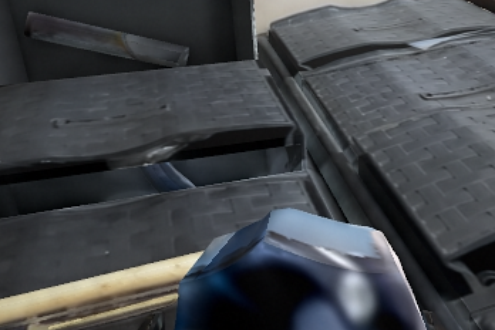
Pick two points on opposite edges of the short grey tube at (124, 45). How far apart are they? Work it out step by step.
Real size ≈ 19.2 cm
Opposite edges: (25, 23), (187, 59)
Size in the image = √((187 - 25)² + (59 - 23)²) = 166 px
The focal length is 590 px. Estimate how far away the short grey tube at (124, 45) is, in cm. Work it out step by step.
Depth = focal length · real size / size in the image = 590 · 19.2 / 166 = 68.2 cm
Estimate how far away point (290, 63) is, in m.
0.69
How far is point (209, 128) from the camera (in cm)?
47.4
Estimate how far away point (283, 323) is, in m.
0.11
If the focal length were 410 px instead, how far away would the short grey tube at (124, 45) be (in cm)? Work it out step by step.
Depth = focal length · real size / size in the image = 410 · 19.2 / 166 = 47.4 cm
